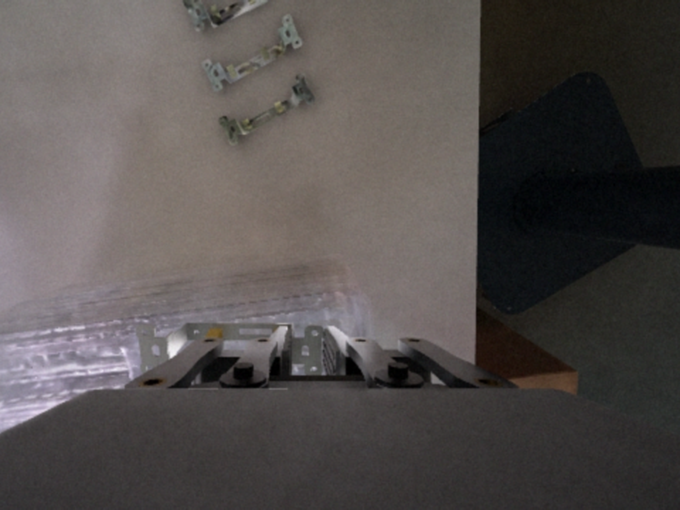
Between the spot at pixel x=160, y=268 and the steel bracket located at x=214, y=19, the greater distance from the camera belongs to the spot at pixel x=160, y=268.
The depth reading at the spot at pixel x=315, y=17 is 302 mm.
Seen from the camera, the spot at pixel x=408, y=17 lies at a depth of 318 mm.
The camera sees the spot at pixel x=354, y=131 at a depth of 332 mm.
